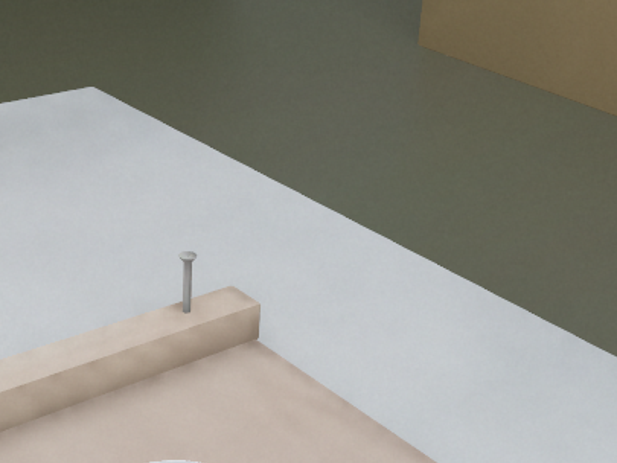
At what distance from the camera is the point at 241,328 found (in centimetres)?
53.1

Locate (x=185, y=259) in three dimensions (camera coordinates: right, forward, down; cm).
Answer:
(-5.2, 50.8, 1.2)

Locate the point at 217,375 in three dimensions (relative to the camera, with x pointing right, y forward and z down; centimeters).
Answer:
(-3.9, 51.0, 6.1)

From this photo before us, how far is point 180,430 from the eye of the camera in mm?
472

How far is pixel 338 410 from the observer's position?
1.612ft

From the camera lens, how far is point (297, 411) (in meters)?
0.489

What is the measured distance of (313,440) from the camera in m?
0.471

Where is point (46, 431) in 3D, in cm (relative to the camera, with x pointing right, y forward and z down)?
(-10.1, 46.7, 7.7)

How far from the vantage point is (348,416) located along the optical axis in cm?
48.8

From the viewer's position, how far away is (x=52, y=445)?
1.505ft

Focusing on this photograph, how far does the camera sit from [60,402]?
479mm

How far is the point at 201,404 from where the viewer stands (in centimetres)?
49.0
